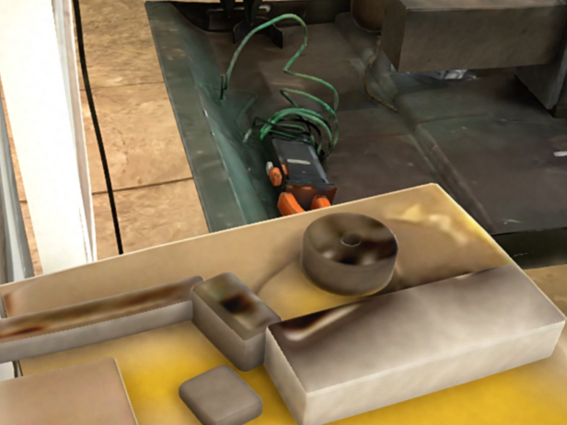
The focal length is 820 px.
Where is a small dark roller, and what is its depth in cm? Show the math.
Position in the image: (368, 265)
Opposite edges: (301, 249), (395, 259)
Size in the image = sqrt((395 - 301)^2 + (259 - 249)^2) = 95 px
True size: about 3.8 cm
Distance from the camera = focal length * true size / size in the image = 820 * 3.8 / 95 = 32.8 cm
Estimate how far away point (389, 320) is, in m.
0.29
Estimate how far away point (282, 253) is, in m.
0.35
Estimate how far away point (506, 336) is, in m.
0.29
